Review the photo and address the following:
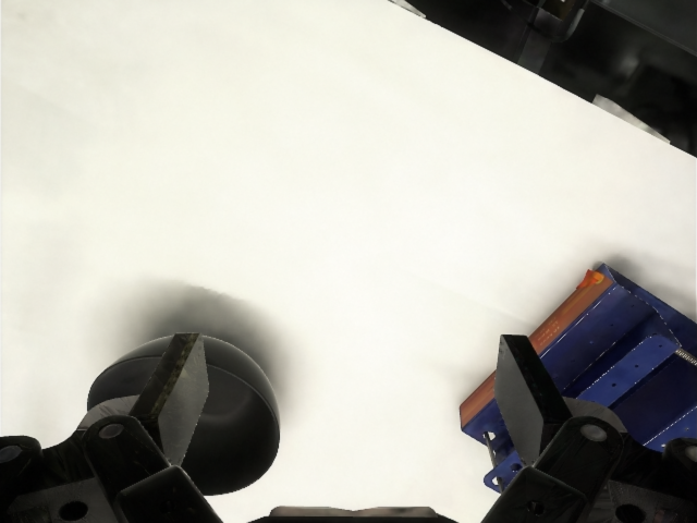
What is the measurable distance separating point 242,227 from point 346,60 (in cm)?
16.1

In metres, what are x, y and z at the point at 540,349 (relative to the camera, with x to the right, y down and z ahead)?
(0.158, 0.072, 0.445)

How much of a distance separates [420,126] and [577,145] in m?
0.110

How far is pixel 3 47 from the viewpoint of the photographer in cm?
37.8

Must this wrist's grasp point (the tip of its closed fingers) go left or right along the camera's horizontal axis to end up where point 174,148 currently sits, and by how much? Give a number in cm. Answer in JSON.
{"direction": "left", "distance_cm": 13.8}

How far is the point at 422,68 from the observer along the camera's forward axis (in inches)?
14.40

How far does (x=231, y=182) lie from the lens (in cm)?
43.6

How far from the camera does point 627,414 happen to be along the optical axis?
438mm

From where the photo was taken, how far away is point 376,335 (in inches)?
19.26

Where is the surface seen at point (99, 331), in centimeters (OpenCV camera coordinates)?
(-24.0, 6.8, 52.2)

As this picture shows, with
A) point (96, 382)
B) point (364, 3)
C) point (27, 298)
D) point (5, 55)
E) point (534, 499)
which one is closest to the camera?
point (534, 499)

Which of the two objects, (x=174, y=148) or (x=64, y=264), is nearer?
(x=174, y=148)

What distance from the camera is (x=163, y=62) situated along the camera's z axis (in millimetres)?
398

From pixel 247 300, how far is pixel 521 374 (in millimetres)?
377

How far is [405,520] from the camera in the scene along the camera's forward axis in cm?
9.5

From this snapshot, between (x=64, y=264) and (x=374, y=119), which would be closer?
(x=374, y=119)

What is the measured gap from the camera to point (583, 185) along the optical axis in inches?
15.57

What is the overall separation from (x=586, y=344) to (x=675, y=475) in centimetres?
35.1

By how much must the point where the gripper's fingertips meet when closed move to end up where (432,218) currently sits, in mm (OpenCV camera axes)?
(67, -58, 261)

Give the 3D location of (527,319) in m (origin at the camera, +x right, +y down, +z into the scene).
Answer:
(0.154, 0.050, 0.464)

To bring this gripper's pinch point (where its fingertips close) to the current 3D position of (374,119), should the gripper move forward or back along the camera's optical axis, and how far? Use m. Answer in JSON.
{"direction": "forward", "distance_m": 0.230}

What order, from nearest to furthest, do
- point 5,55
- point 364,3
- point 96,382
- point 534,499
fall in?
point 534,499, point 364,3, point 5,55, point 96,382

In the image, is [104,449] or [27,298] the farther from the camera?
[27,298]

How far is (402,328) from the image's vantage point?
1.584ft

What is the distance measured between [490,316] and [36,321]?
418 millimetres

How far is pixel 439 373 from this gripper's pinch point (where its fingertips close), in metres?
0.351

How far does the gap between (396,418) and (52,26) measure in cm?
43.6
